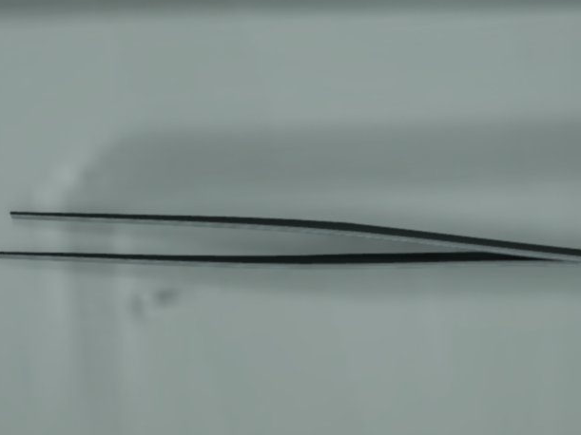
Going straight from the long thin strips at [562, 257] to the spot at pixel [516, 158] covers 24 mm.
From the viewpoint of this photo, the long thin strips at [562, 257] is 252 mm away.
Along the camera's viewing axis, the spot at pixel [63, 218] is 238 mm out.
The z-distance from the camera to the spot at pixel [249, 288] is 244 mm.
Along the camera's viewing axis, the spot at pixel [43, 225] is 239 mm out.
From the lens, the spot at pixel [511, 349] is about 251 mm away.
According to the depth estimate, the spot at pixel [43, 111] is 244 mm from the camera.
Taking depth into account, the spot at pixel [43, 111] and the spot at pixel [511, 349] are 108 mm apart.
